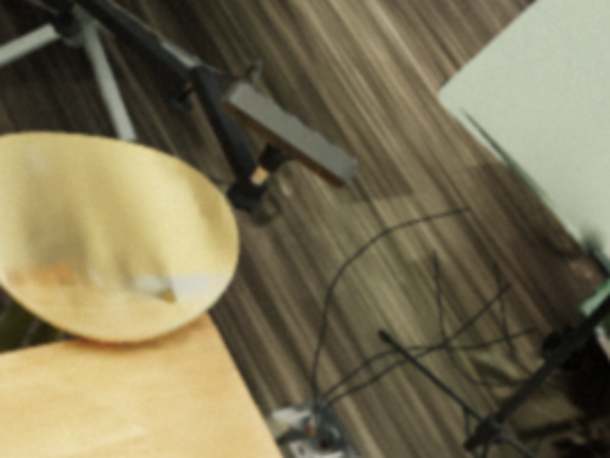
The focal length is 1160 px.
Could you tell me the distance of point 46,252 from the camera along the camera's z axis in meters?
1.482

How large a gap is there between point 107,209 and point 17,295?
8.95 inches

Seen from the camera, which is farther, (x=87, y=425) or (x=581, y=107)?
(x=581, y=107)

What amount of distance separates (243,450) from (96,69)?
4.684 ft

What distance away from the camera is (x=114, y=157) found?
1634 millimetres

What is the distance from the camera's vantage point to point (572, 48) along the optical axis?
1714 mm

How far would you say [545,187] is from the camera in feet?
5.987

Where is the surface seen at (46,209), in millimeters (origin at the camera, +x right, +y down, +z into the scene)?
(-332, -25, 1527)

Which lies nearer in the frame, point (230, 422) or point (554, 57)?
point (230, 422)

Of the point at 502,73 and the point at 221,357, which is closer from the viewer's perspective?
the point at 221,357

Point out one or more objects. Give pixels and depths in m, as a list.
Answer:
- stool (82,232): 1.539 m

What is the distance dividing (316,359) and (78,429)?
4.238ft

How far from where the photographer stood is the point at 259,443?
1499mm

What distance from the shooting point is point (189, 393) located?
1494mm

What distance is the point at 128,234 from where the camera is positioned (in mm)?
1570

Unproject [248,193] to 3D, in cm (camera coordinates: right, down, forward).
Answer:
(-6.9, -4.3, 142.5)

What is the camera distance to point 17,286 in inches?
55.17

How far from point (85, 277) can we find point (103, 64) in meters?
1.294
